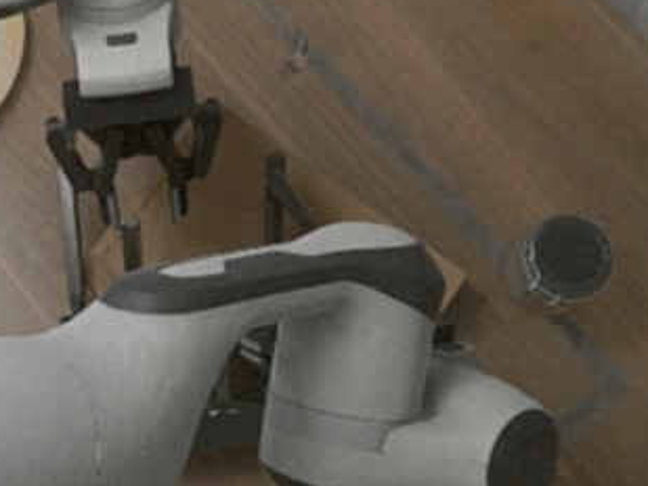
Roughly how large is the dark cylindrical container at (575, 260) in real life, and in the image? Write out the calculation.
Actual span ~ 10.2 cm
Edge pixels: (505, 275), (612, 250)
Apparent span = sqrt((612 - 505)**2 + (275 - 250)**2) = 110 px
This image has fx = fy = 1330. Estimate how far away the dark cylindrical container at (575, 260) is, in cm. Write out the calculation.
Distance = focal length * actual span / apparent span = 1330 * 10.2 / 110 = 123.3 cm
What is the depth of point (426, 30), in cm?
131.3
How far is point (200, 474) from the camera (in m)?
1.197
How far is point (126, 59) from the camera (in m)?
0.892
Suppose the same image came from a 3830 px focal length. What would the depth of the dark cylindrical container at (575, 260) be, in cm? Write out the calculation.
Distance = focal length * actual span / apparent span = 3830 * 10.2 / 110 = 355.1 cm
